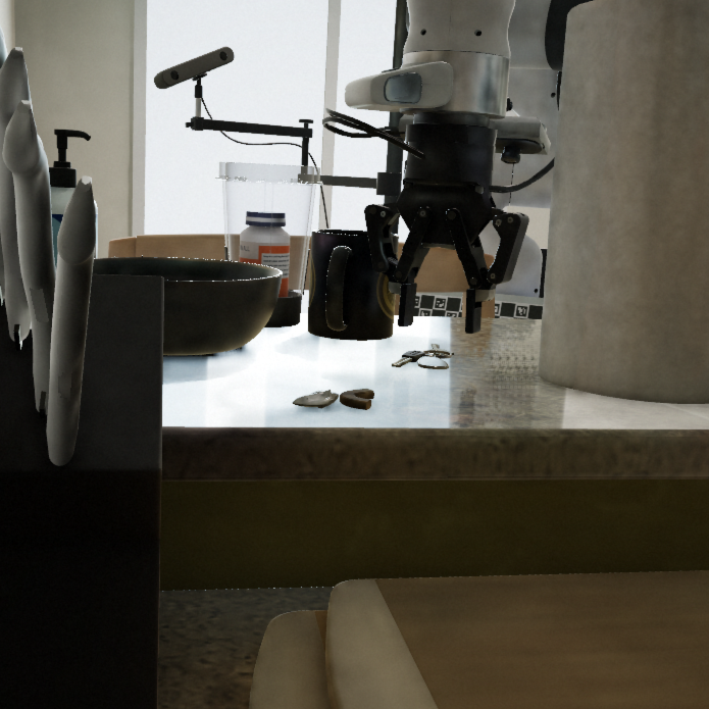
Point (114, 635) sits 39.1 centimetres from the camera.
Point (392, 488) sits 63.3 centimetres from the camera.
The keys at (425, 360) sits 80.9 centimetres from the camera.
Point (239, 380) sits 71.2 centimetres from the camera.
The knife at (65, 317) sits 31.0 centimetres from the camera.
